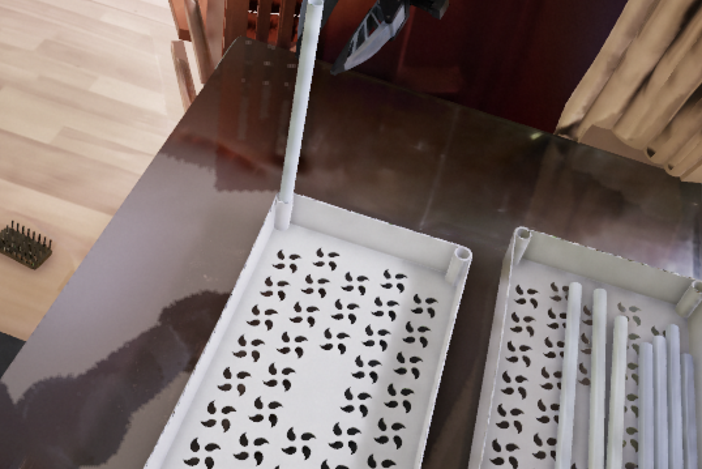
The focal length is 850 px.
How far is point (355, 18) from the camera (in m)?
1.09
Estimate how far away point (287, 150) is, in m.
0.80
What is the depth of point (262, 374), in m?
0.75
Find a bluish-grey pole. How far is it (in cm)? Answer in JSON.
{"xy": [646, 453], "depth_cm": 74.7}
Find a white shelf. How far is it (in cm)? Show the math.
Position in the image: (316, 403)
Endpoints: (214, 330), (435, 400)
Size in the image = √((435 - 214)² + (400 - 330)²) = 232 px
Real size ≈ 20.7 cm
Depth = focal length × real size / size in the image = 850 × 20.7 / 232 = 75.8 cm
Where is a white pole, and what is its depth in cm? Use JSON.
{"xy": [299, 105], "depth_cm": 75.4}
